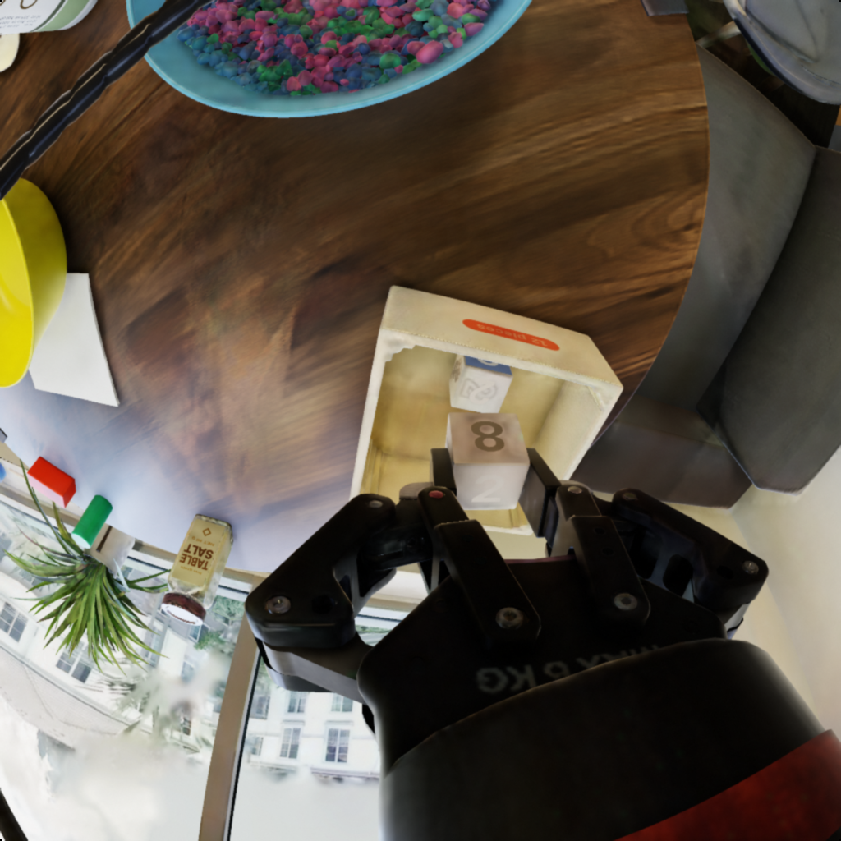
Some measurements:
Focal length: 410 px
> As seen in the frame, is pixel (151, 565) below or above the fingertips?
In the frame, pixel (151, 565) is below the fingertips.
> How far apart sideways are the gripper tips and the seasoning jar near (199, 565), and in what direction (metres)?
From here, 0.229 m left.
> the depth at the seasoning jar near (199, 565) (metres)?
Roughly 0.330 m.
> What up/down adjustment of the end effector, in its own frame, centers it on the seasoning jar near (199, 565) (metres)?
Shift 0.161 m down to line up.
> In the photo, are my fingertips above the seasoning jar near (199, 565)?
Yes.
